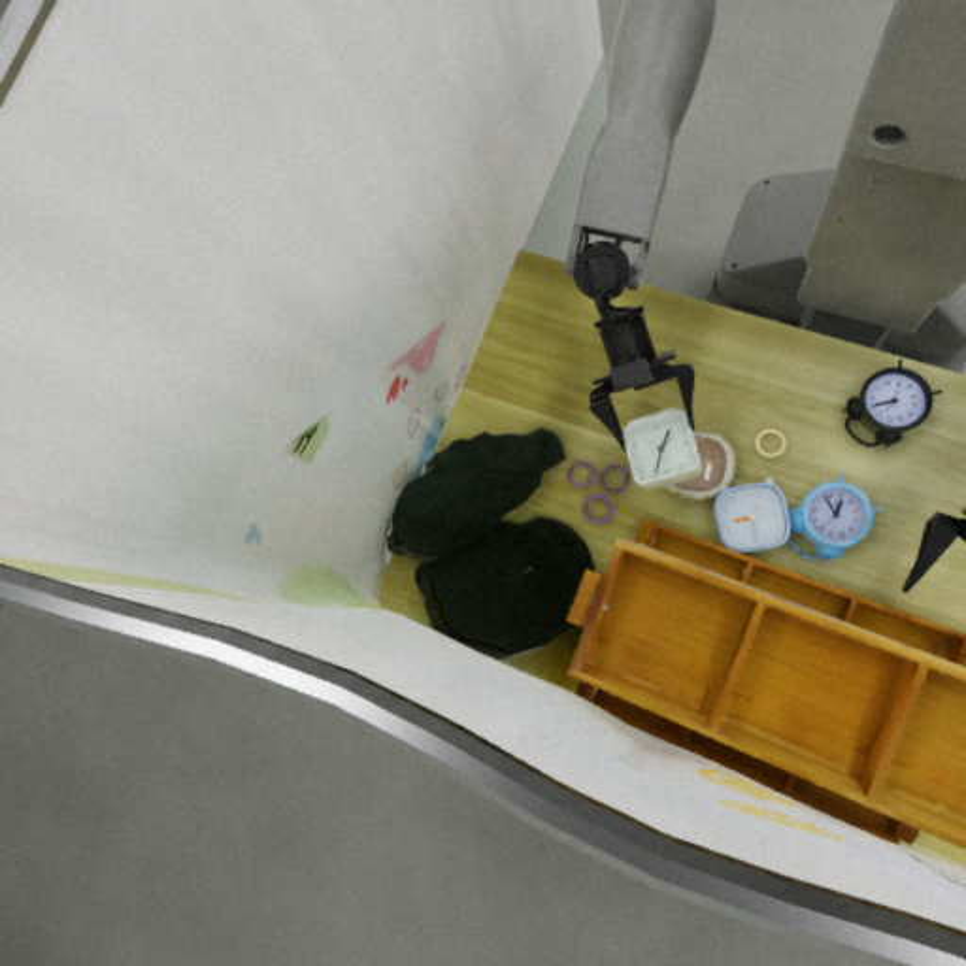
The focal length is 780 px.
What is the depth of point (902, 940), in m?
0.243
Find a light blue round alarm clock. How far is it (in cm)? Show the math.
Position in the image: (842, 502)
Edges: (796, 552), (861, 492)
Apparent span = sqrt((861 - 796)^2 + (552 - 492)^2) = 88 px
Physical span: about 11.1 cm
Depth = focal length * physical span / apparent span = 780 * 11.1 / 88 = 98.4 cm
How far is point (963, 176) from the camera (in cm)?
66.5
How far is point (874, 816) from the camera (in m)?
0.965
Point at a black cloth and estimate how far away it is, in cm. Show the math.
Position in the image: (472, 483)
Edges: (387, 542), (548, 430)
Apparent span = sqrt((548 - 387)^2 + (542 - 430)^2) = 196 px
Physical span: about 28.4 cm
Depth = focal length * physical span / apparent span = 780 * 28.4 / 196 = 113.0 cm
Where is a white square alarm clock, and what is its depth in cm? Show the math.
Position in the image: (665, 463)
Edges: (651, 415), (671, 484)
Apparent span = sqrt((671 - 651)^2 + (484 - 415)^2) = 72 px
Physical span: about 9.2 cm
Depth = focal length * physical span / apparent span = 780 * 9.2 / 72 = 99.7 cm
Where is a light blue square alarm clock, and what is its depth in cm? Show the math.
Position in the image: (742, 510)
Edges: (715, 522), (788, 510)
Apparent span = sqrt((788 - 715)^2 + (522 - 510)^2) = 74 px
Physical span: about 9.4 cm
Depth = focal length * physical span / apparent span = 780 * 9.4 / 74 = 99.1 cm
